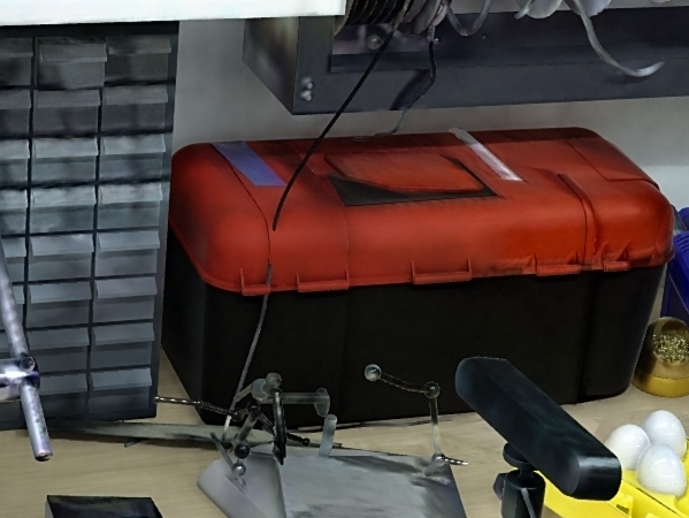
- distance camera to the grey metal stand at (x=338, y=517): 2.06 meters
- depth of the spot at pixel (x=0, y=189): 2.12 meters
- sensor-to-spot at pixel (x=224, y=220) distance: 2.19 meters
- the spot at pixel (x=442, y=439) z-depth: 2.28 meters
